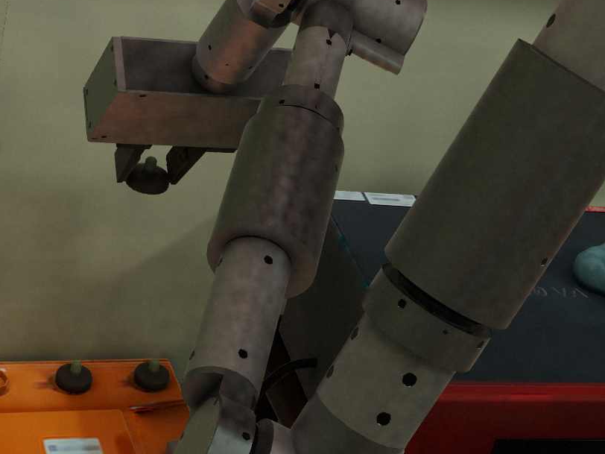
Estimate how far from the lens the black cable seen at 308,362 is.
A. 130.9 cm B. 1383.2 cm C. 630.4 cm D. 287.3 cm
A
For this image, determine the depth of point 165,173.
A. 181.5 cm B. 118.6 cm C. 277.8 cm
B
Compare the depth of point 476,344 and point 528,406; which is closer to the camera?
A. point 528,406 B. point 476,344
B
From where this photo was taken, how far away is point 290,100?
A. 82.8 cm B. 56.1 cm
A
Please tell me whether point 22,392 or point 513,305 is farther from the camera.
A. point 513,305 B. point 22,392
B
